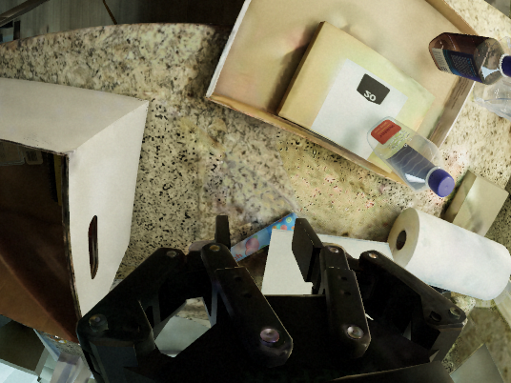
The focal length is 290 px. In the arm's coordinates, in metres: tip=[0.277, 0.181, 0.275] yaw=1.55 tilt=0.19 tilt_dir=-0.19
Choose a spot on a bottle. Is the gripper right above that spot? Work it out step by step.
Bottle: pixel (468, 63)
Spot straight below the gripper: (243, 110)
Error right in the picture ~ 0.308 m
Error up in the picture ~ 0.150 m
Picture right, in the arm's axes = (cos(yaw), sin(yaw)) = (cos(1.55), sin(1.55)) = (0.021, 1.000)
Picture up, in the arm's axes = (-sin(yaw), cos(yaw)) = (-1.000, 0.021)
Move = error right * picture right + error up * picture up = 0.308 * (0.021, 1.000) + 0.150 * (-1.000, 0.021) = (-0.144, 0.311) m
Goal = tip + move = (0.277, 0.181) + (-0.144, 0.311) = (0.133, 0.492) m
Length of the move = sqrt((-0.144)**2 + 0.311**2) = 0.343 m
Lined up (within 0.02 m)? 0.343 >= 0.02, so no
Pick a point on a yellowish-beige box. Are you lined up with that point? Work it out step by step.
Yellowish-beige box: pixel (331, 81)
Spot straight below the gripper: (243, 110)
Error right in the picture ~ 0.125 m
Error up in the picture ~ 0.066 m
Picture right, in the arm's axes = (cos(yaw), sin(yaw)) = (cos(1.55), sin(1.55)) = (0.021, 1.000)
Picture up, in the arm's axes = (-sin(yaw), cos(yaw)) = (-1.000, 0.021)
Move = error right * picture right + error up * picture up = 0.125 * (0.021, 1.000) + 0.066 * (-1.000, 0.021) = (-0.063, 0.126) m
Goal = tip + move = (0.277, 0.181) + (-0.063, 0.126) = (0.214, 0.307) m
Length of the move = sqrt((-0.063)**2 + 0.126**2) = 0.141 m
Lined up (within 0.02 m)? 0.141 >= 0.02, so no
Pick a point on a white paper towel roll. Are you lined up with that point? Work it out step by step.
White paper towel roll: pixel (435, 251)
Spot straight below the gripper: (243, 110)
Error right in the picture ~ 0.354 m
Error up in the picture ~ -0.165 m
Picture right, in the arm's axes = (cos(yaw), sin(yaw)) = (cos(1.55), sin(1.55)) = (0.021, 1.000)
Picture up, in the arm's axes = (-sin(yaw), cos(yaw)) = (-1.000, 0.021)
Move = error right * picture right + error up * picture up = 0.354 * (0.021, 1.000) + (-0.165) * (-1.000, 0.021) = (0.172, 0.351) m
Goal = tip + move = (0.277, 0.181) + (0.172, 0.351) = (0.449, 0.532) m
Length of the move = sqrt(0.172**2 + 0.351**2) = 0.391 m
Lined up (within 0.02 m)? 0.391 >= 0.02, so no
